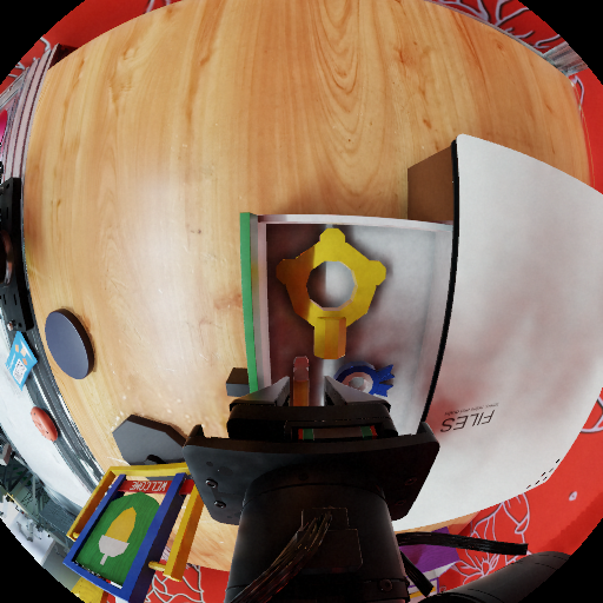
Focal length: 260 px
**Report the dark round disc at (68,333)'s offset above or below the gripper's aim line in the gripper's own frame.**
Up 2.6 cm

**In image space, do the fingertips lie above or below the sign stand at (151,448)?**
Above

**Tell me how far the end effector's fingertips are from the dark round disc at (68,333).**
25.1 cm

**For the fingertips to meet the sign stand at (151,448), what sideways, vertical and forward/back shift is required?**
Left 17.5 cm, down 11.1 cm and forward 1.3 cm

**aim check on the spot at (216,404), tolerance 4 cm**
No

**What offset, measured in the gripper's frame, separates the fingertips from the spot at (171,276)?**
Left 10.8 cm, up 7.9 cm and forward 2.1 cm

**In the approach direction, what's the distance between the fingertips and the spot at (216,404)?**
2.5 cm

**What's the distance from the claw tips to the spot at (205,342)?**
9.0 cm

